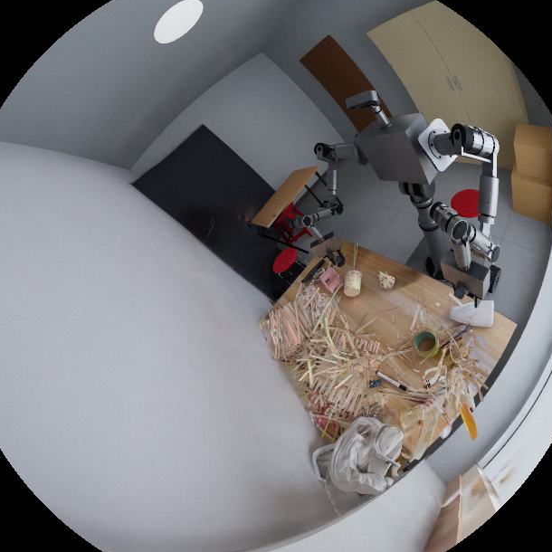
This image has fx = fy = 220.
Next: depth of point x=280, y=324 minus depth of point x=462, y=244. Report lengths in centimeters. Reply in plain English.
The camera's distance to point x=280, y=324 is greater than its distance to point x=462, y=244 by 88.6 centimeters.

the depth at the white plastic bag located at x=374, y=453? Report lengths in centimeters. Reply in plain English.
The z-distance from the camera to the white plastic bag located at x=374, y=453 is 45.9 centimeters.

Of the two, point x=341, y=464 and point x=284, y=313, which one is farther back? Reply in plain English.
Of point x=341, y=464 and point x=284, y=313, the one farther from the camera is point x=284, y=313.

